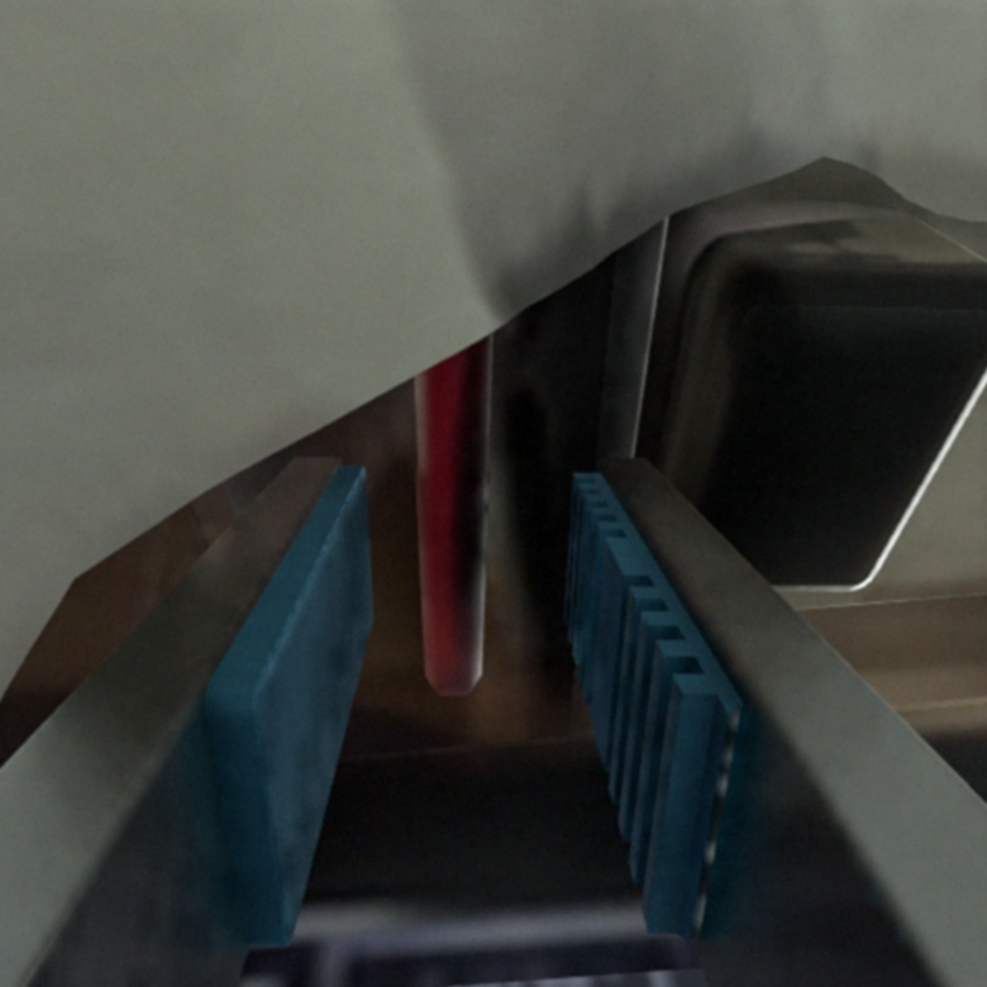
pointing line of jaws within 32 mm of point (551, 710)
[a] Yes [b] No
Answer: [b]
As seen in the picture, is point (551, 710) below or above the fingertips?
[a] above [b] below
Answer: [b]
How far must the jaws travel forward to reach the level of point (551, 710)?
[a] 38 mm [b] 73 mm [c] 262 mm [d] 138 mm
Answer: [a]
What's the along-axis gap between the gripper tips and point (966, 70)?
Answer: 7 mm.
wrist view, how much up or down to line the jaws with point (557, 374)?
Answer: 19 mm up.
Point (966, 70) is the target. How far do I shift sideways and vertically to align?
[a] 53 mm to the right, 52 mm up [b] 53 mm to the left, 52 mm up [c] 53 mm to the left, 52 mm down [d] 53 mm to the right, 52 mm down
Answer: [a]
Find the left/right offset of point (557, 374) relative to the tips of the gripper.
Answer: 12 mm to the right.
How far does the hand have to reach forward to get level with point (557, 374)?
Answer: 12 mm.
